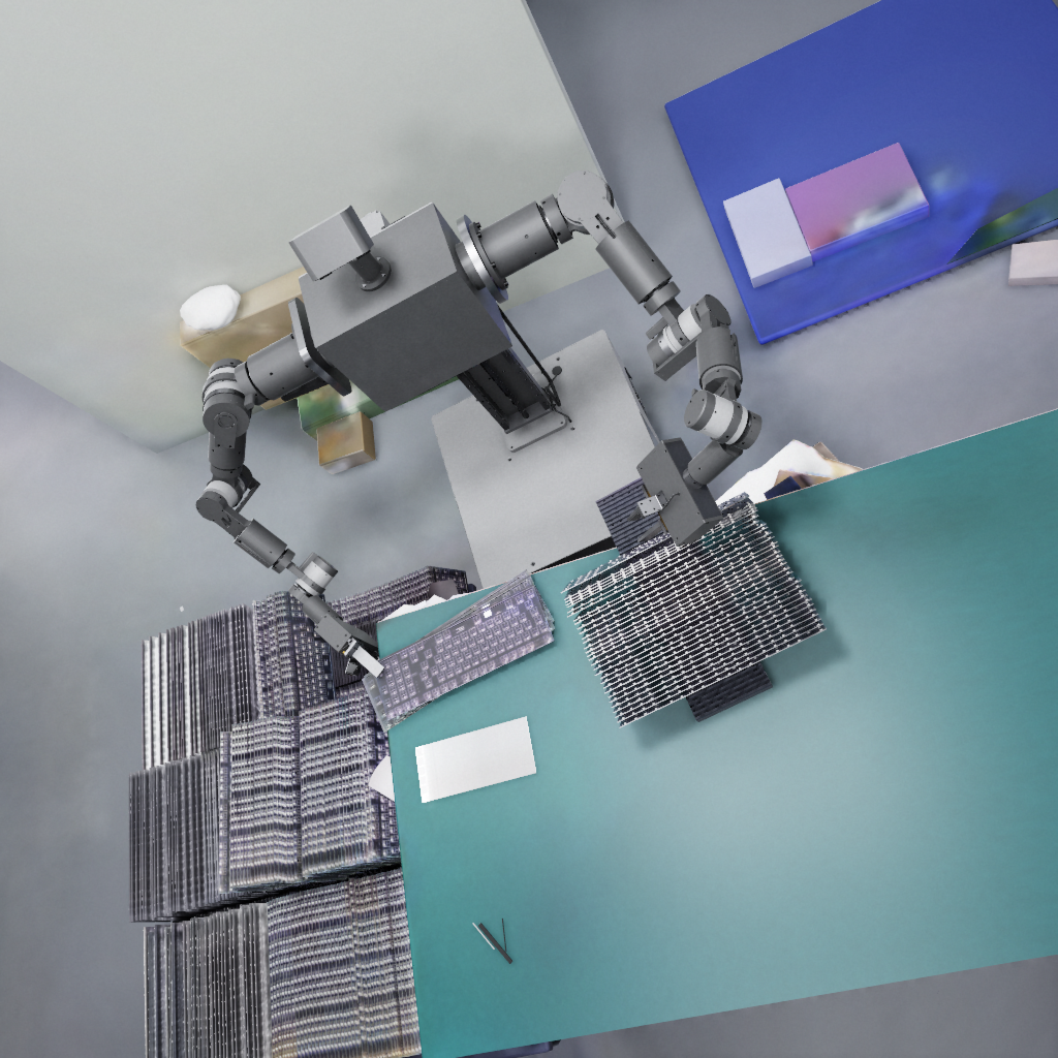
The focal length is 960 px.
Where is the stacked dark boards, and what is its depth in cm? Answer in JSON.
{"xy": [271, 781], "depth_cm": 220.7}
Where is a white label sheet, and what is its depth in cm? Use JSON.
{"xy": [460, 771], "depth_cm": 180.3}
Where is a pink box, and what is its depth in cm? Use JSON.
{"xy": [848, 209], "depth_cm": 269.3}
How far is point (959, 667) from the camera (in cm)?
155.1
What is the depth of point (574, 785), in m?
1.716
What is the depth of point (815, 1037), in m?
2.107
